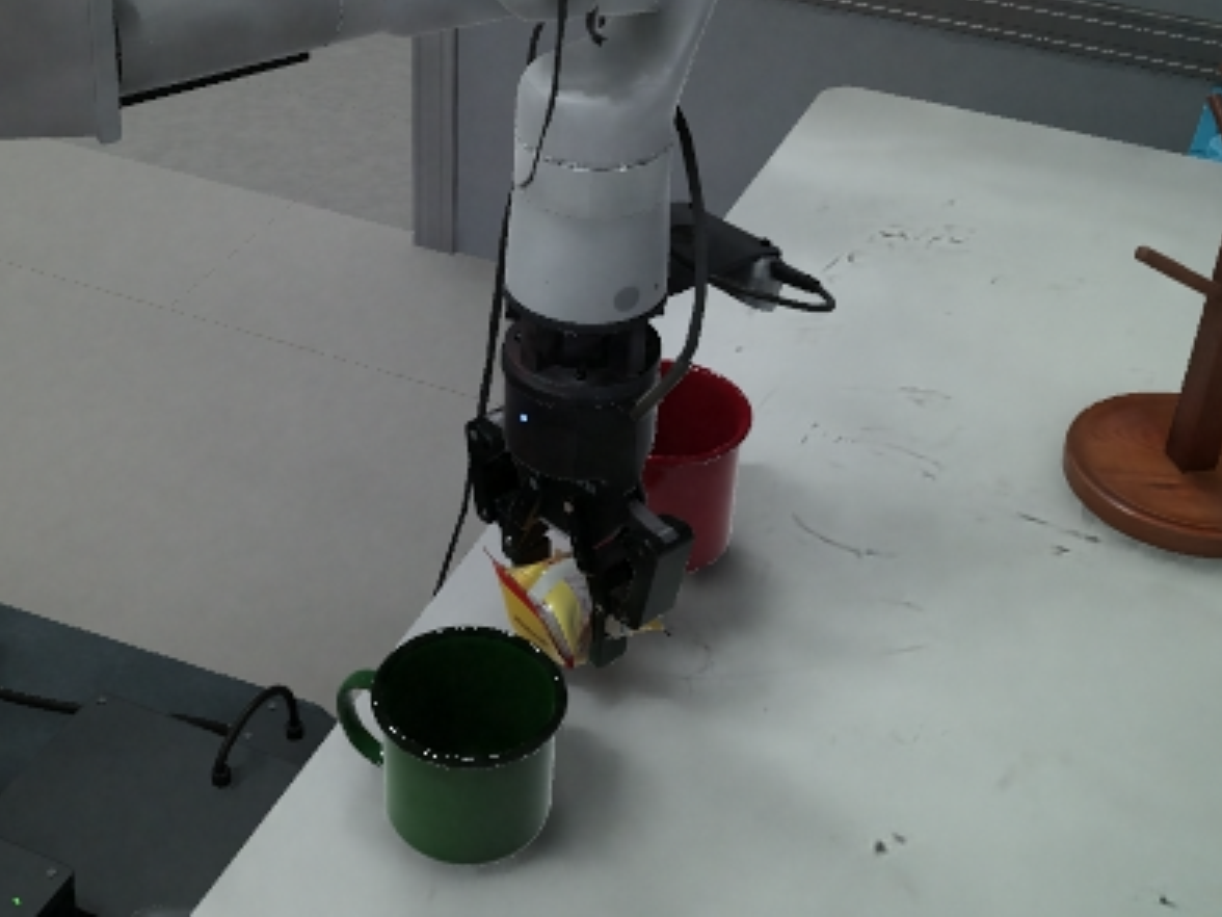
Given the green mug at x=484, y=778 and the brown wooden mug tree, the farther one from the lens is the brown wooden mug tree.
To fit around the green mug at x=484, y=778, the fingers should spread 0.10 m.
